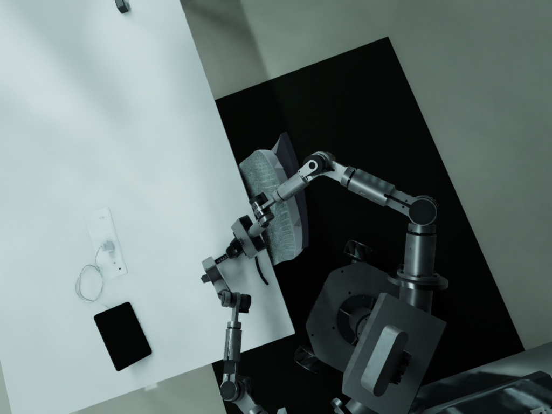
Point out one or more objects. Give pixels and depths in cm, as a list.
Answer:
- black tablet (129, 347): 160.7 cm
- charging cable (79, 286): 162.3 cm

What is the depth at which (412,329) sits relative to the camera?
109.1 cm

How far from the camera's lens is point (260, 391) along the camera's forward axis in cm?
231.3

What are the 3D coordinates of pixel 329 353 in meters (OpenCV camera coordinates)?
(0.260, 0.711, 2.007)

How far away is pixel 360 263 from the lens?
205.9 centimetres

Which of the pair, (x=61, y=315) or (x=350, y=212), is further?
(x=350, y=212)

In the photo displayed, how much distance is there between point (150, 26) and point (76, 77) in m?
0.404

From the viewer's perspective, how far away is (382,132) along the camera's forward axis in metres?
2.478

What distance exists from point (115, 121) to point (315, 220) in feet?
3.962

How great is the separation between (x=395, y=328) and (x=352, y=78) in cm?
193.1

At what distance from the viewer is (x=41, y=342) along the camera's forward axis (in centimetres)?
170.3

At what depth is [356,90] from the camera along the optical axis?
253.1 centimetres

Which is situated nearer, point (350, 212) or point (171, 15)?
point (171, 15)

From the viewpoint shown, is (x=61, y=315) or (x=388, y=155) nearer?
(x=61, y=315)

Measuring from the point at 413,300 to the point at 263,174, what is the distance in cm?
71.0

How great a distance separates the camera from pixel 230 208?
1.721 metres

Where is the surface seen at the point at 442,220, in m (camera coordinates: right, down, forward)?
(0.953, 0.079, 2.370)

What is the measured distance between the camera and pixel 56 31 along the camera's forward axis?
75.49 inches
